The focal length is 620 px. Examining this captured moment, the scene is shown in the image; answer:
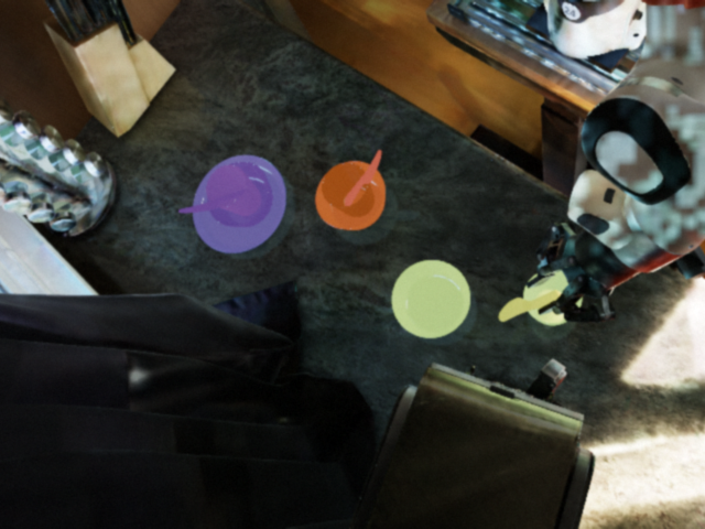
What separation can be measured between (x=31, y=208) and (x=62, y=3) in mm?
351

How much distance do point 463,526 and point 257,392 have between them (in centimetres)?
43.3

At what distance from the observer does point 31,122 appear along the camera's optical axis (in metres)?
1.024

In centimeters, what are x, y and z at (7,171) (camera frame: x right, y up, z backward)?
(-57.6, 15.5, -102.5)

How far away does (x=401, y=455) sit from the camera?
604 millimetres

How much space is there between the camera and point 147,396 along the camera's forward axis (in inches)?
28.02

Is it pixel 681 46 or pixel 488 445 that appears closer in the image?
pixel 488 445

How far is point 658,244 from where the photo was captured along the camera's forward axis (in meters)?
0.644

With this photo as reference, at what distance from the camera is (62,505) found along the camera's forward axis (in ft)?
1.486

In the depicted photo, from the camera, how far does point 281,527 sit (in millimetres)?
734

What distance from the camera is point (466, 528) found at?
56.8 centimetres

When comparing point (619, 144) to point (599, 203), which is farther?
point (599, 203)

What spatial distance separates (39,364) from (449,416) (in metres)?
0.388

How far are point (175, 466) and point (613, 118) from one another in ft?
1.746

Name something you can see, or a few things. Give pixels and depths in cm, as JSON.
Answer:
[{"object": "orange cup", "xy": [337, 191], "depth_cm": 105.2}, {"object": "yellow green bowl", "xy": [434, 312], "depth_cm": 98.7}]

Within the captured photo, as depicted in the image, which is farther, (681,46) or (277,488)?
(277,488)

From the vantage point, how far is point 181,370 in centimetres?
79.0

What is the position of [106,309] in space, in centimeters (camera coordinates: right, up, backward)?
(-31.2, -5.7, -78.3)
